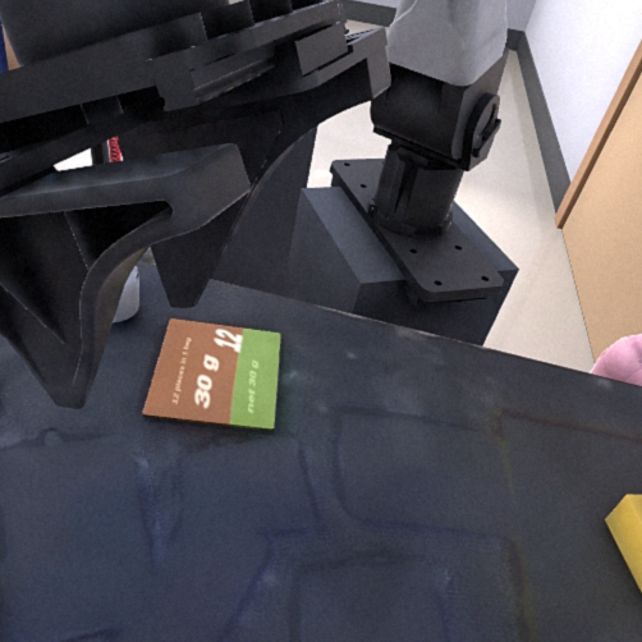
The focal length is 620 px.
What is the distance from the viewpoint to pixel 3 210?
0.12 meters

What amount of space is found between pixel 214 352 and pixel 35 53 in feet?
0.82

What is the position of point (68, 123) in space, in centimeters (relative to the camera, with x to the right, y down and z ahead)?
(-6.6, -5.2, 15.4)

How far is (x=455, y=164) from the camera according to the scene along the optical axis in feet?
1.51

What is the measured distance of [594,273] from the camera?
66.51 inches

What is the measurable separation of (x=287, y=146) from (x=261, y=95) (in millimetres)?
49

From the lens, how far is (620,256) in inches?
61.21

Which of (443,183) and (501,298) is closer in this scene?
(443,183)

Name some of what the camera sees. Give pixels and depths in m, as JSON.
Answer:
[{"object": "green brown medicine carton", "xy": [214, 371], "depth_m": 0.361}]

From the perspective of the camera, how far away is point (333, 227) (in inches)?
20.38

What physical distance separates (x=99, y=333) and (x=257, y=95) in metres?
0.07

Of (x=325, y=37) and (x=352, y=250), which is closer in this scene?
(x=325, y=37)

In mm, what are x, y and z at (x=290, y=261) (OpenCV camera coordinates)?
(-30, -59, 604)

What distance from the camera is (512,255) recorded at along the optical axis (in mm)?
1875

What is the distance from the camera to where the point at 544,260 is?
1883 mm

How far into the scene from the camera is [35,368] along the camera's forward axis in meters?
0.19

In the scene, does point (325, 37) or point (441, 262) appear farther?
point (441, 262)

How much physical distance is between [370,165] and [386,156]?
0.10 m
